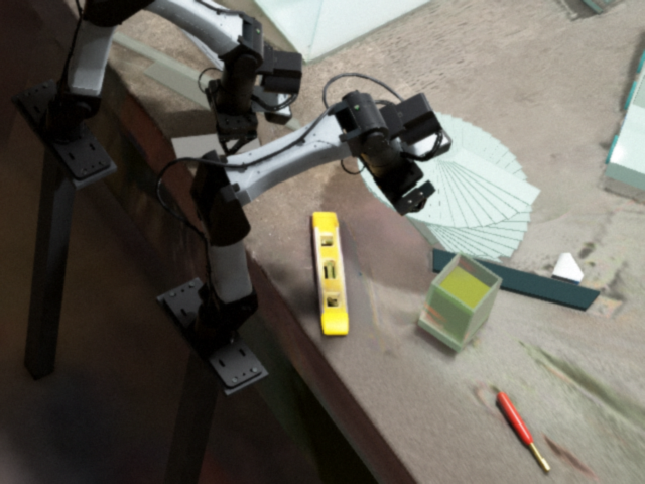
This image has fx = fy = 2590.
<question>From the green glass container at (460, 324), how far is the small white angular block at (567, 274)?</question>
<answer>The distance of the green glass container at (460, 324) from the small white angular block at (567, 274) is about 0.26 m.</answer>
<question>distance camera the yellow spirit level at (334, 291)</question>
<answer>The yellow spirit level at (334, 291) lies at roughly 4.23 m from the camera.</answer>
<question>How far does the long translucent strip at (171, 64) lie from the point of view of this shot?</question>
<answer>The estimated depth of the long translucent strip at (171, 64) from the camera is 4.44 m.</answer>
